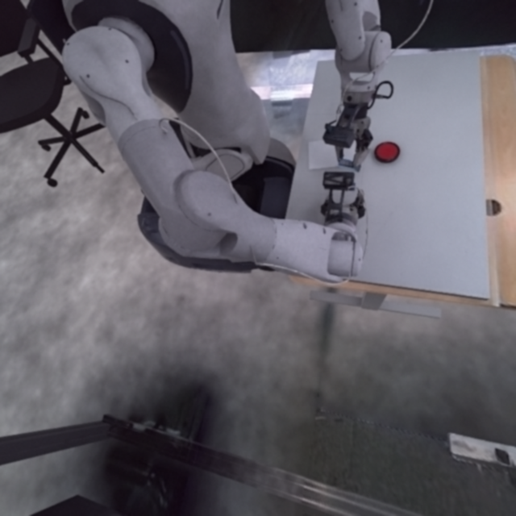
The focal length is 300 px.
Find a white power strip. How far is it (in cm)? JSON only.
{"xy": [484, 447], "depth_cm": 102.1}
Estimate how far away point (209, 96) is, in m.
0.713
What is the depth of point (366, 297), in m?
1.137
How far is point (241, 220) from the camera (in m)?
0.461
